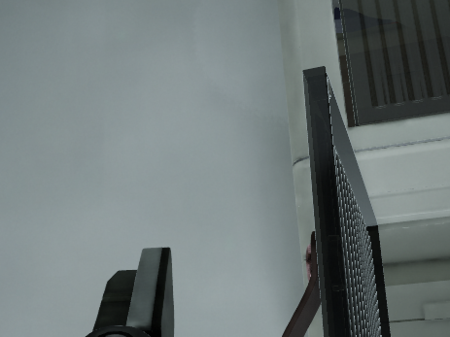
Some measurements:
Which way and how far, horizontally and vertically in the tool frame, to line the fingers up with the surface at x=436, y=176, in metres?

Aligning the claw with the surface at x=436, y=176 in the end effector's frame takes 0.105 meters to the right and 0.052 meters down.

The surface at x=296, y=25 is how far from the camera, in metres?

The surface at x=296, y=25 lies at roughly 0.452 meters from the camera.

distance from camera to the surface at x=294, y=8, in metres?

The distance from the camera to the surface at x=294, y=8 is 0.458 meters.

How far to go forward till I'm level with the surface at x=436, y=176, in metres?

The approach depth from the fingertips to the surface at x=436, y=176 is about 0.214 meters.

